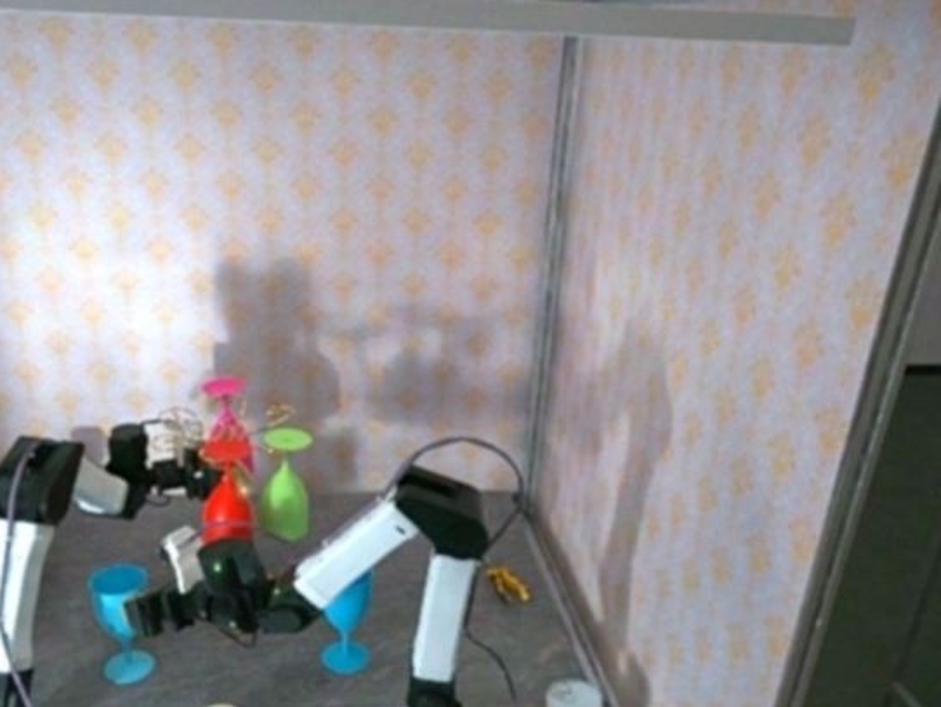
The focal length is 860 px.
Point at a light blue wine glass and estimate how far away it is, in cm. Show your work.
Location: (124, 582)
Edge pixels: (115, 566), (130, 682)
Apparent size = √((130 - 115)² + (682 - 566)²) = 117 px
Real size ≈ 18.4 cm
Distance = focal length × real size / apparent size = 860 × 18.4 / 117 = 135.2 cm
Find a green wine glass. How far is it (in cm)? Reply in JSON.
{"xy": [278, 515], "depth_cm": 138.7}
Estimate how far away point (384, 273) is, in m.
1.730
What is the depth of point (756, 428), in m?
0.970
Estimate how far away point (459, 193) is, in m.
1.674
